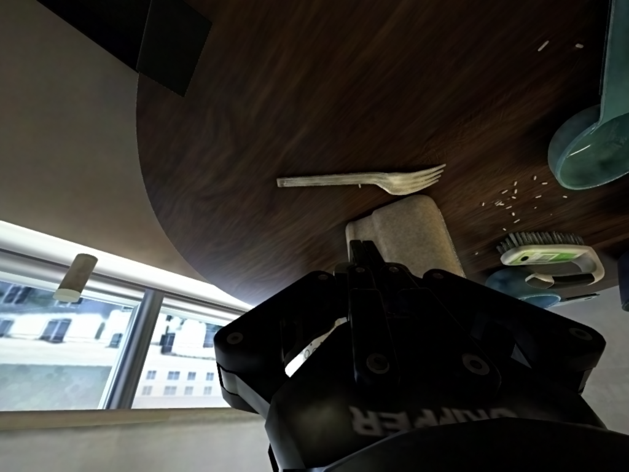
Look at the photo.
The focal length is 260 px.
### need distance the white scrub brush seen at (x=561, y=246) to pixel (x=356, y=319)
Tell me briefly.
The distance of the white scrub brush seen at (x=561, y=246) from pixel (x=356, y=319) is about 0.356 m.

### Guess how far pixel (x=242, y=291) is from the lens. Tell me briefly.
Relative to the camera, pixel (x=242, y=291) sits at a depth of 0.444 m.

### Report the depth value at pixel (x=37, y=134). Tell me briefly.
The z-distance from the camera to pixel (x=37, y=134) is 0.677 m.

